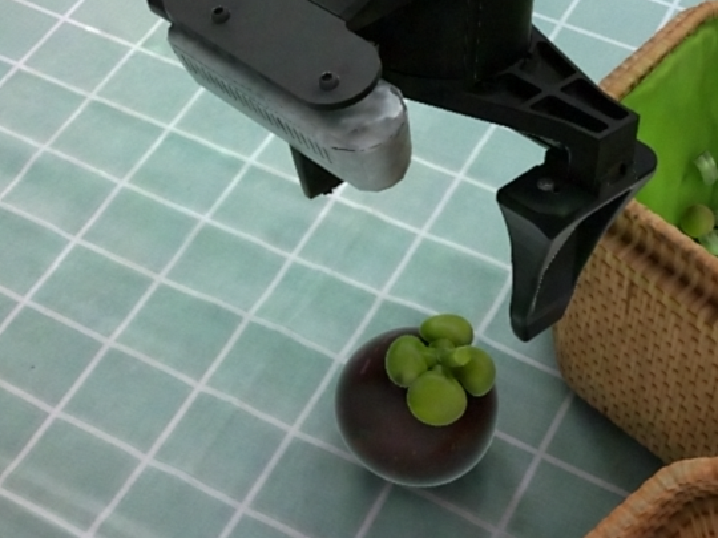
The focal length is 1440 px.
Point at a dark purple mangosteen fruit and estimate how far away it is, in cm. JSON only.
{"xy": [419, 421], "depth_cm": 53.7}
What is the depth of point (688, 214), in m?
0.60
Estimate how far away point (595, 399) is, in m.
0.59
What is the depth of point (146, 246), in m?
0.66
